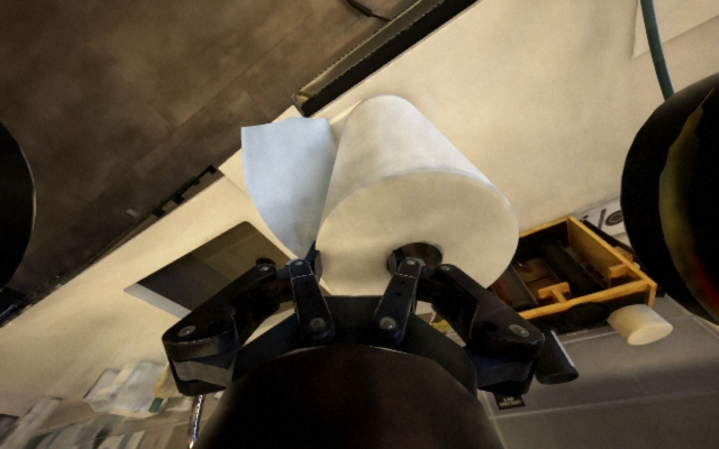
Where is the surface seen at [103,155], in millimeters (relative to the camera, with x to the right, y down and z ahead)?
(-1475, -399, 1293)

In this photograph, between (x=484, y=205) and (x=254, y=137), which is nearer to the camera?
(x=484, y=205)

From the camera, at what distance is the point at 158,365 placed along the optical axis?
1.003 meters

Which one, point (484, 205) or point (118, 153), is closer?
point (484, 205)

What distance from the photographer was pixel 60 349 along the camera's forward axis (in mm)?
912

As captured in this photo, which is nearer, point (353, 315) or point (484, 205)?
point (353, 315)

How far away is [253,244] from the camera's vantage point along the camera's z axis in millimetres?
877

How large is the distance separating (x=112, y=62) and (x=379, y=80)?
1.438 metres

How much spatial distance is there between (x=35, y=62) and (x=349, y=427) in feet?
6.360

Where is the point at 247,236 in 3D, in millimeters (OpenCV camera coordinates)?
(-425, 45, 851)

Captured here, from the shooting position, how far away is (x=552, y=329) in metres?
0.435

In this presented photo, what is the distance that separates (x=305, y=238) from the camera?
0.221 meters

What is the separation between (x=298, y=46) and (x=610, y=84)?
1.092 meters

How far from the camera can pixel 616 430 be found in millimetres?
376

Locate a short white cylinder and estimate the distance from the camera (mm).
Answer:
[644,330], 375 mm

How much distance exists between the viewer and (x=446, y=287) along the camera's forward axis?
12.4cm

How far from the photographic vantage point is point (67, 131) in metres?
1.211

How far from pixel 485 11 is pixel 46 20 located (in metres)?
1.706
